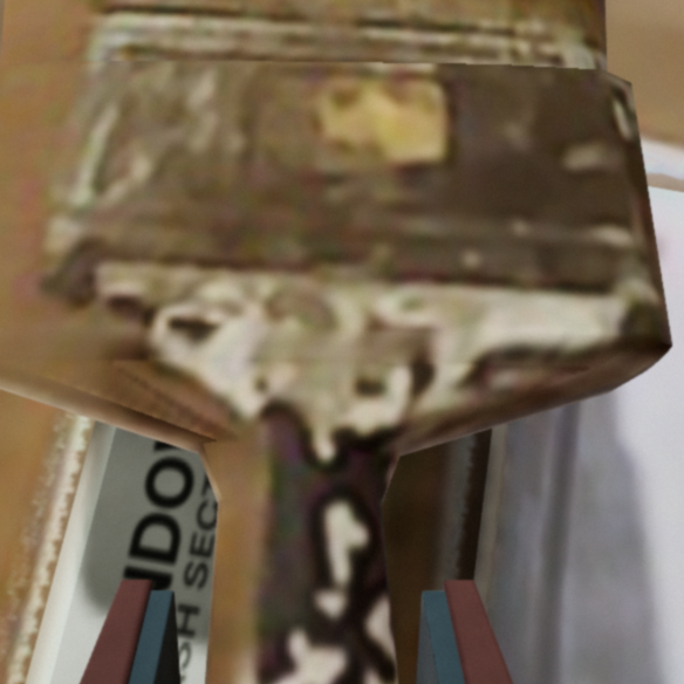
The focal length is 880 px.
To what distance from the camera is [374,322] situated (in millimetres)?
130

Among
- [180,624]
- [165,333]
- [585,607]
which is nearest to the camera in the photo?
[165,333]

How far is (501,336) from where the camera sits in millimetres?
131

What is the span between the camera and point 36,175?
138 millimetres

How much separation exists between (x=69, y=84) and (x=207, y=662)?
94mm

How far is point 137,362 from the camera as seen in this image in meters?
0.131

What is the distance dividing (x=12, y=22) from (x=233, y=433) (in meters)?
0.088

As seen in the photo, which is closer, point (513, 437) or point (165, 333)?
point (165, 333)

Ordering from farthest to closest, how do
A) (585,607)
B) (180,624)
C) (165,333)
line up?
1. (585,607)
2. (180,624)
3. (165,333)

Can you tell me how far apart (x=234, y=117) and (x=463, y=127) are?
1.47 inches

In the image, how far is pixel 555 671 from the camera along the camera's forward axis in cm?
20.0

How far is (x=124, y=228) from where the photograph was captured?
0.134 meters

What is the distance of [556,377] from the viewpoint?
0.438 feet

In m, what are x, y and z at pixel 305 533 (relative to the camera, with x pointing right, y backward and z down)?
(-0.005, -0.124, 0.027)

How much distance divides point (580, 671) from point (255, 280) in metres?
0.125

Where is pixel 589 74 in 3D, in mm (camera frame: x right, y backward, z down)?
(42, -149, -45)

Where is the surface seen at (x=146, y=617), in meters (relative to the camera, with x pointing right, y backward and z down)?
(-0.025, -0.113, 0.035)

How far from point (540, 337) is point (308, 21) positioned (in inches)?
2.79

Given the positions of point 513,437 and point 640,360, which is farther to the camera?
point 513,437

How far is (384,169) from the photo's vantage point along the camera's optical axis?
14.0 centimetres

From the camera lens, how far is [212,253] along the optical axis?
133 millimetres
